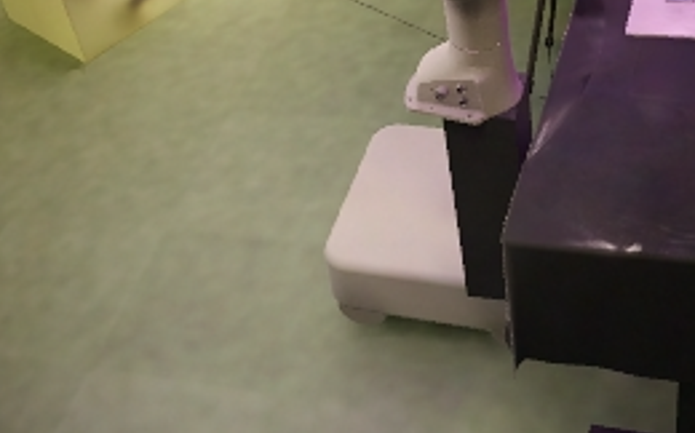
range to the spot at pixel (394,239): 2.7 meters
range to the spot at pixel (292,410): 2.7 meters
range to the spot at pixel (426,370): 2.7 meters
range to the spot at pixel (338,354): 2.8 meters
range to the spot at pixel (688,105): 2.1 meters
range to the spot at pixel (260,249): 3.1 meters
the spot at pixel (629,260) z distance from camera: 1.9 meters
